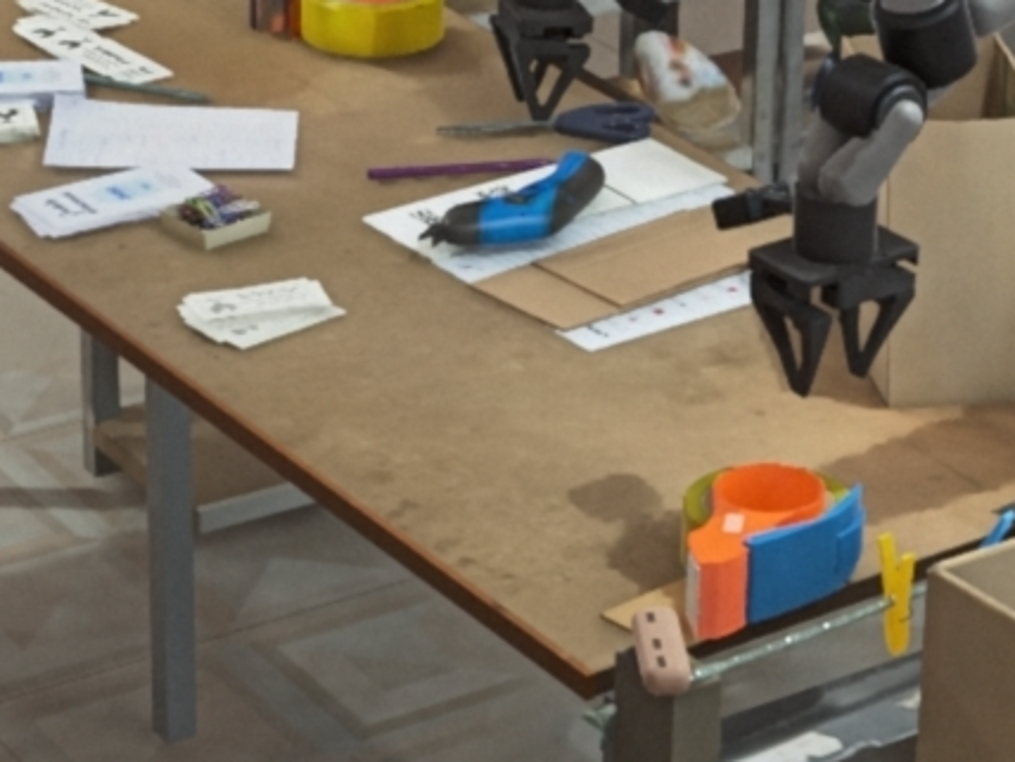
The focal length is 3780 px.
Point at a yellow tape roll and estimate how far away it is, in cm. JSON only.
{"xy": [385, 22], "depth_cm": 341.4}
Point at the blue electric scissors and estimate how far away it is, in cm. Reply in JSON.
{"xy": [567, 186], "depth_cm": 308.6}
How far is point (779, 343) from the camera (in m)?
2.541
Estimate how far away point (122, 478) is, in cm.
462.7
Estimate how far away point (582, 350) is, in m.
2.873
